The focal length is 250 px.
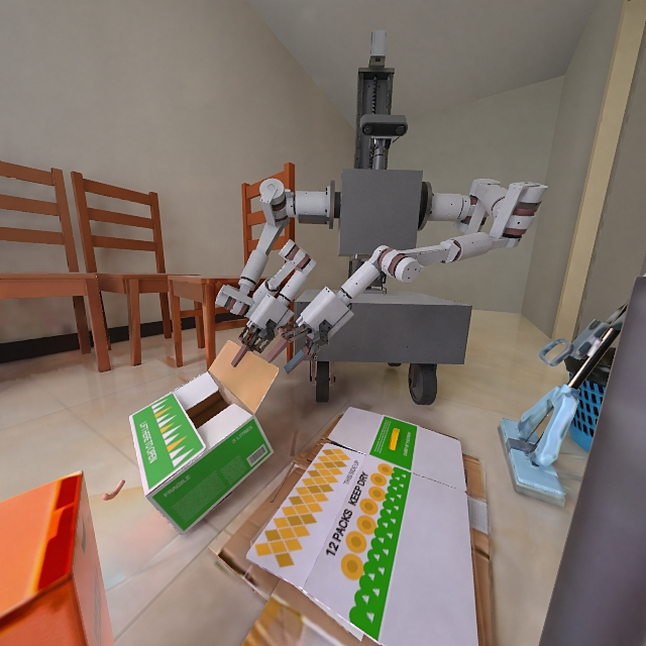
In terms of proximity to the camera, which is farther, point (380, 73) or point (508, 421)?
point (380, 73)

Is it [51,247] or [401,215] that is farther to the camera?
[51,247]

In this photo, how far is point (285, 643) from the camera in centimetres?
31.7

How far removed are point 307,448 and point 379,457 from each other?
0.655 feet

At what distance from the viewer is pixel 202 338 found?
153.5 cm

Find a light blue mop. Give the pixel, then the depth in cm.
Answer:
[530, 474], 56.9 cm

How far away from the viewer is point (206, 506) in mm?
470

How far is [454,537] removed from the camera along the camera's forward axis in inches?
16.46

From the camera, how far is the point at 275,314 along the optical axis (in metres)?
0.643

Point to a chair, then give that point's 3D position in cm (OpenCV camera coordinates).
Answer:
(14, 287), at (-115.4, -13.4, 92.9)

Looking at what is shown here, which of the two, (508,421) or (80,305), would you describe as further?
(80,305)

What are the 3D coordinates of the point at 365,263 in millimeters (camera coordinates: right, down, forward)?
(89, -122, 513)

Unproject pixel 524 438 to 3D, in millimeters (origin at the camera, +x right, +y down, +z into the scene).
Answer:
(566, 325, 697)

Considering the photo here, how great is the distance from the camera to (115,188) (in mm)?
1398

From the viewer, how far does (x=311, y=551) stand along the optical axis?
1.259ft

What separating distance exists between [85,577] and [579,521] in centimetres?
30.8

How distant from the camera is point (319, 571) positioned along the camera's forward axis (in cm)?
35.7

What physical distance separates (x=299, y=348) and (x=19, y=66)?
1.926m

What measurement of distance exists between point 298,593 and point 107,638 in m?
0.235
